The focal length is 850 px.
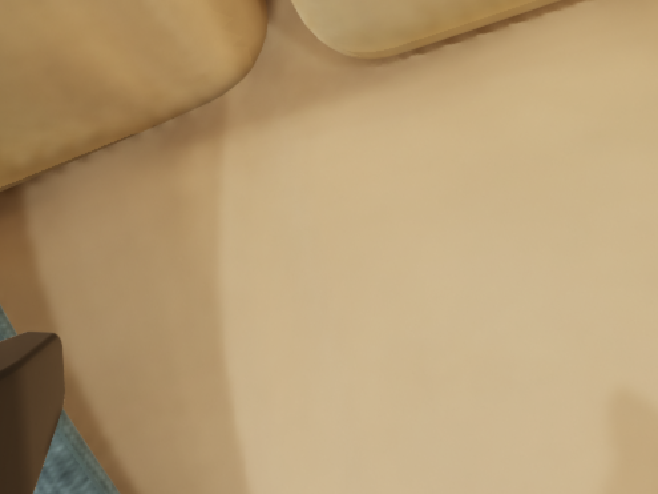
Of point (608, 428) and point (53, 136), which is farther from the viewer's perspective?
point (53, 136)

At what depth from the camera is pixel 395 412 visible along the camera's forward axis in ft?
1.161

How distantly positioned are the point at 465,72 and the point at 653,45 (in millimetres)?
84

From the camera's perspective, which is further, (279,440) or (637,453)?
(279,440)

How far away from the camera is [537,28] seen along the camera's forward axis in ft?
1.314

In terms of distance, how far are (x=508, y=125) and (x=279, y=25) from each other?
0.461 feet

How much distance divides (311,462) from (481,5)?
215 mm

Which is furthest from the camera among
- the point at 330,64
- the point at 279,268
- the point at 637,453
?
the point at 330,64

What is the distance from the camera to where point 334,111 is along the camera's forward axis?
419 mm

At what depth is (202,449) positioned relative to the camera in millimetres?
375

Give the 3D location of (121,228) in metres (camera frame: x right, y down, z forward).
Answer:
(-0.105, -0.009, 0.435)

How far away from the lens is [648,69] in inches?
14.73

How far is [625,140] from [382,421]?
0.159 m

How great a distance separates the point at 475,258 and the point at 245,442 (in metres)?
0.127

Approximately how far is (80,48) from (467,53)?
0.603 ft

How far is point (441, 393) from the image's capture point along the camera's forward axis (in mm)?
350

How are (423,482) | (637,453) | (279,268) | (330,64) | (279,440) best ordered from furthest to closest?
(330,64) > (279,268) > (279,440) > (423,482) > (637,453)

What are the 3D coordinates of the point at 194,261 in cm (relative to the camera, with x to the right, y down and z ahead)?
(-6.5, 0.7, 41.2)

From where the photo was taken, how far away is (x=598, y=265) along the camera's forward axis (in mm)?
348

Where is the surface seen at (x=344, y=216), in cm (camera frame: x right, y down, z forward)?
(0.7, -1.4, 39.5)

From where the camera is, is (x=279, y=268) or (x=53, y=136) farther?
(x=53, y=136)

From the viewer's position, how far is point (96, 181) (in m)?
0.452

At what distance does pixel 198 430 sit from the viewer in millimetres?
379
